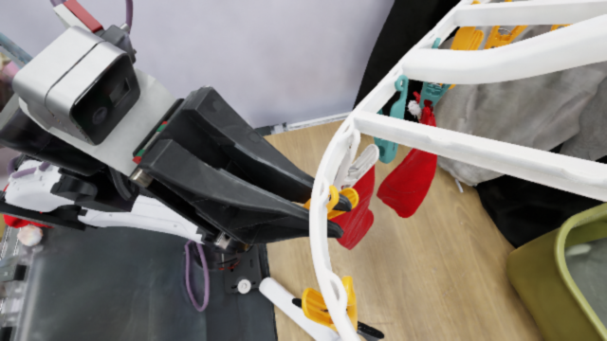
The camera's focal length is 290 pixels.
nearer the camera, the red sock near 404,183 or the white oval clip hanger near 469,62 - The white oval clip hanger
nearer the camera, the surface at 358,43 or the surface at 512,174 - The surface at 512,174
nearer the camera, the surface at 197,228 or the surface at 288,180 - The surface at 288,180
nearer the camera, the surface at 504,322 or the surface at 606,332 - The surface at 606,332
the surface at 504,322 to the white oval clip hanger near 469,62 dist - 50 cm
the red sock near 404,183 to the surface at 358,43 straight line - 31 cm
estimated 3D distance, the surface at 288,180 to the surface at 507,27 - 37 cm
